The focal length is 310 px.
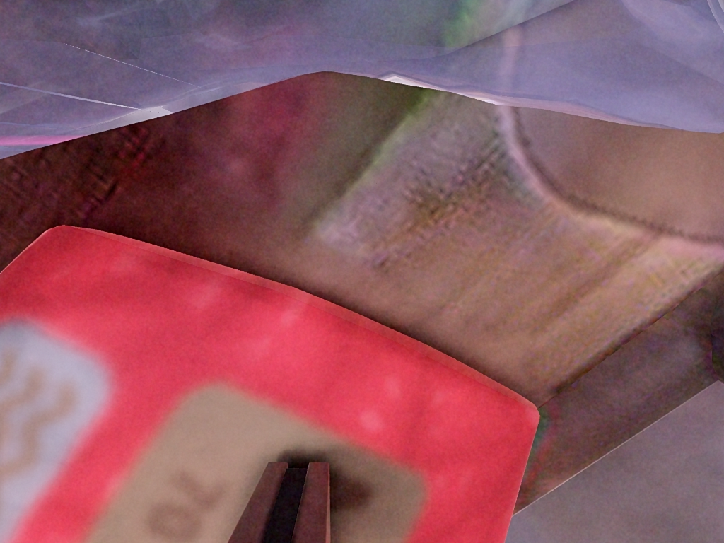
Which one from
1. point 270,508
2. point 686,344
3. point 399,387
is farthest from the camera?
point 686,344

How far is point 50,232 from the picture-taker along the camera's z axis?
7.7 cm

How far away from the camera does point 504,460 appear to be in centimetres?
8.7

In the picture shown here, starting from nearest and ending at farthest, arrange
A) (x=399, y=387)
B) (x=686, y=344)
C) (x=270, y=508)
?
(x=270, y=508)
(x=399, y=387)
(x=686, y=344)

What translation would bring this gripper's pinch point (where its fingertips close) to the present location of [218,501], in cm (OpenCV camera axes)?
(-1.8, -0.1, 0.2)

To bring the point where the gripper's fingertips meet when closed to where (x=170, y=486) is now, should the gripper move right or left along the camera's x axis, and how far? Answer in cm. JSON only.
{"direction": "left", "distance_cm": 2.8}

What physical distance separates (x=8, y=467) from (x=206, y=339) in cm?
4.5

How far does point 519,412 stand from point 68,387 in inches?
4.48

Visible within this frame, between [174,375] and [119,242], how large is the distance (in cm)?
3.8

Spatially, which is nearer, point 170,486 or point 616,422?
point 170,486

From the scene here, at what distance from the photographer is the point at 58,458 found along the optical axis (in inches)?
2.61

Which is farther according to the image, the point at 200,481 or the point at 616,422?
the point at 616,422

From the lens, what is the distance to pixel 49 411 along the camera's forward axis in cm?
6.7

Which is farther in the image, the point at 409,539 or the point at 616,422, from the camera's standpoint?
the point at 616,422

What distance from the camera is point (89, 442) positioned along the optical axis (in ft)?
0.220

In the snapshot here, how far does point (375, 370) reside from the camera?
0.275 ft

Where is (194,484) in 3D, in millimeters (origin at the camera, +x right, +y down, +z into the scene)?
(-37, 48, 70)

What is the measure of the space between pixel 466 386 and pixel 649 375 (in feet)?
0.246

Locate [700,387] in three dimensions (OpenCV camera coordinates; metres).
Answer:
(0.120, 0.041, 0.111)

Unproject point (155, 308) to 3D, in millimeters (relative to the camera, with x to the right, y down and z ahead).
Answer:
(-49, 9, 74)

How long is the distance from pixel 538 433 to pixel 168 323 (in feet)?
0.442

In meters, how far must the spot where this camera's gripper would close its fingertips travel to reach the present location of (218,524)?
0.018

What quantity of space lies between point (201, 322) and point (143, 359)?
0.014 meters

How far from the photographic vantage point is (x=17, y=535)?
0.212 feet

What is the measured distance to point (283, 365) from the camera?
78mm

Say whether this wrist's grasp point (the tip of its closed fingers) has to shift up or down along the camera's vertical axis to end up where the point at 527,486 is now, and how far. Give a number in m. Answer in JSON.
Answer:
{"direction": "down", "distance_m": 0.033}

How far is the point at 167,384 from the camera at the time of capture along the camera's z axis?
0.071 meters
